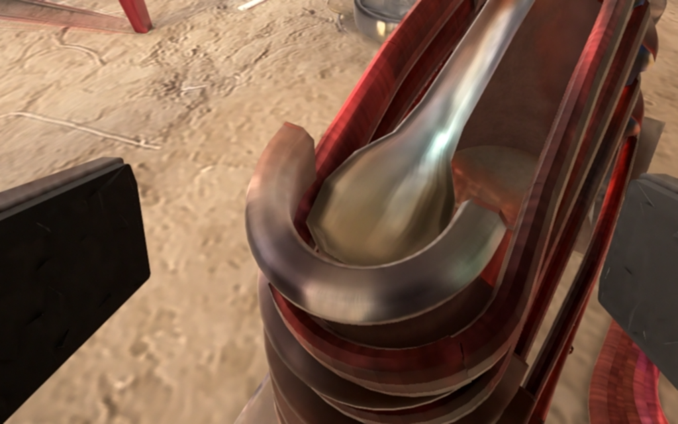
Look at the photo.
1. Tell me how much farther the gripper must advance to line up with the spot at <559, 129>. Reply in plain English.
Roughly 0.024 meters.
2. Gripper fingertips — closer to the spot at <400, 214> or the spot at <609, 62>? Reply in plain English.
The answer is the spot at <400, 214>.
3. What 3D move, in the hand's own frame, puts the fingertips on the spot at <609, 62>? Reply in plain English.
Move 0.060 meters right, 0.029 meters up and 0.046 meters forward.
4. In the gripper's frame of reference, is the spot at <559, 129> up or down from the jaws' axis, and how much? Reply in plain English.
Should be 0.015 meters up.
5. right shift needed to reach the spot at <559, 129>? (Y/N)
Y.
